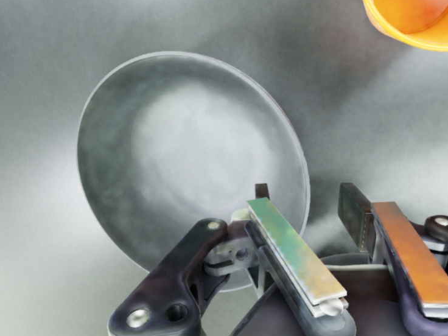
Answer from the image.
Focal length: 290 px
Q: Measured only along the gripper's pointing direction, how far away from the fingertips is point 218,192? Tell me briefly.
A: Approx. 75 mm.
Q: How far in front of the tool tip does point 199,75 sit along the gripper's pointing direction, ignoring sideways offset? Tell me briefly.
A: 63 mm or so.
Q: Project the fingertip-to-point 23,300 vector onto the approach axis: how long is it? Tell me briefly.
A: I'd say 159 mm.
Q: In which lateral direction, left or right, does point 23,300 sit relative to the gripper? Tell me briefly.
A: Left, that's it.
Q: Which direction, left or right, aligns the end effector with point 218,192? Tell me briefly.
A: Left!
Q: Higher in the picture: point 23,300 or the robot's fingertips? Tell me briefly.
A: In the picture, the robot's fingertips appear higher than point 23,300.
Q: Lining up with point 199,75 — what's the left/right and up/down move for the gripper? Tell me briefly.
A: Correction is 68 mm to the left and 68 mm up.
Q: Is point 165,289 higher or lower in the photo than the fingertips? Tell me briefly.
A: Point 165,289 is lower in the photo.
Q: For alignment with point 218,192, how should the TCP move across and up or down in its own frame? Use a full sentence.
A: Move the gripper 58 mm to the left and 31 mm down.
